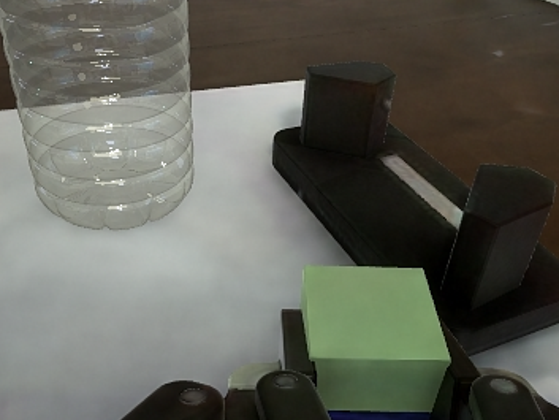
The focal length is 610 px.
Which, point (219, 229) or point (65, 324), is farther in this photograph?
point (219, 229)

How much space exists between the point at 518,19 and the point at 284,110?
0.277 meters

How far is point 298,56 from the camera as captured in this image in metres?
0.415

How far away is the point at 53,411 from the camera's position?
17.0 centimetres

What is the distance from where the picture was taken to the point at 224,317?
204mm

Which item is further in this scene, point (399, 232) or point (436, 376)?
point (399, 232)

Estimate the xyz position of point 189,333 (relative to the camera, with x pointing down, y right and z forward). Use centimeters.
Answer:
(4.0, -3.0, 19.7)

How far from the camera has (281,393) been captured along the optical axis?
116mm

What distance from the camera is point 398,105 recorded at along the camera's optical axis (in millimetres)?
362

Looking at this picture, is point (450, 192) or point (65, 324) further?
point (450, 192)

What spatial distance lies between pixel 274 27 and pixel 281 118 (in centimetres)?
15.8

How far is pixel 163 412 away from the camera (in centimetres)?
10.8

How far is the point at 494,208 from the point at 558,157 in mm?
166

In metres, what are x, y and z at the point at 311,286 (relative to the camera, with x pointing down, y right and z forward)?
(0.019, 0.008, 0.153)

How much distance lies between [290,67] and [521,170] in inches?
8.92

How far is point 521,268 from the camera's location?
7.78 inches

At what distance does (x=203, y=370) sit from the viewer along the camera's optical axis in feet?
0.608
